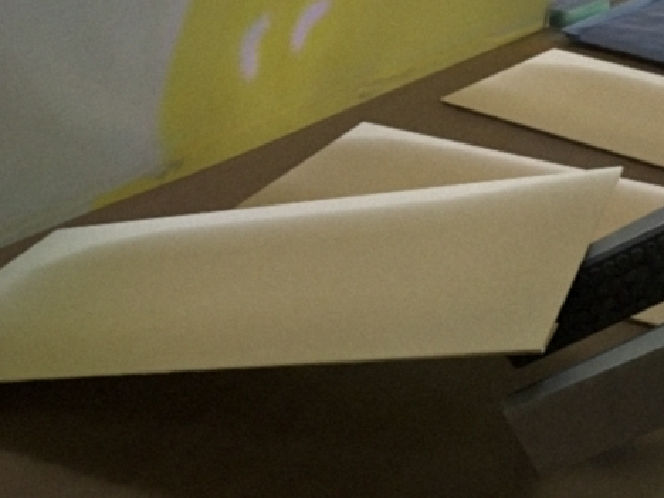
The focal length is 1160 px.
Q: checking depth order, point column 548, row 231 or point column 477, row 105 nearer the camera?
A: point column 548, row 231
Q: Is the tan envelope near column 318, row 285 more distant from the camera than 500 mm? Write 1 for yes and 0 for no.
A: 0
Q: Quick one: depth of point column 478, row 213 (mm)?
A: 337 mm
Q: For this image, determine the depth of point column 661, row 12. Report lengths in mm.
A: 678 mm
